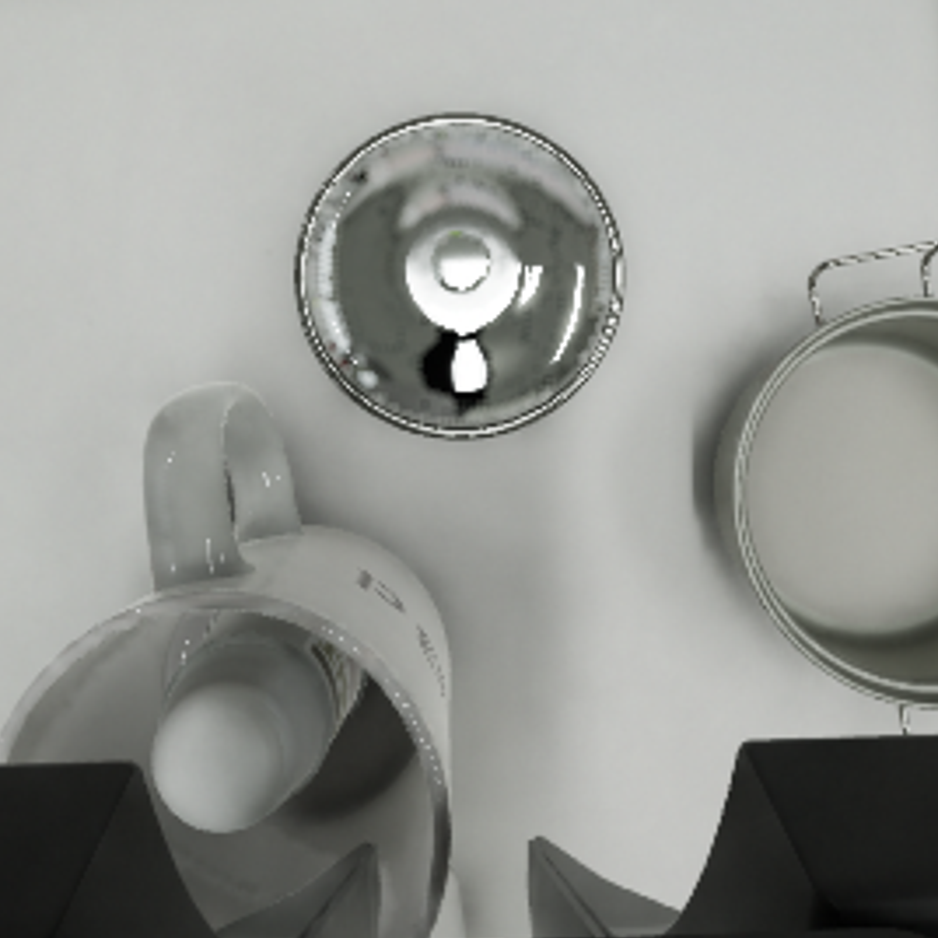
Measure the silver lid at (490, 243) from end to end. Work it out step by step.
Real size ≈ 9.4 cm
Endpoints: (343, 392), (573, 161)
Apparent size = √((573 − 343)² + (392 − 161)²) = 326 px
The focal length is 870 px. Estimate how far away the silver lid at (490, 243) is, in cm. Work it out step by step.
Distance = focal length × real size / apparent size = 870 × 9.4 / 326 = 25.1 cm
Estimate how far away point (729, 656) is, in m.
0.243
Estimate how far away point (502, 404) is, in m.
0.242
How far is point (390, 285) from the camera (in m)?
0.240
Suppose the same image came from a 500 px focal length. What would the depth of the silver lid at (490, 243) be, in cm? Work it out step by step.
Distance = focal length × real size / apparent size = 500 × 9.4 / 326 = 14.4 cm
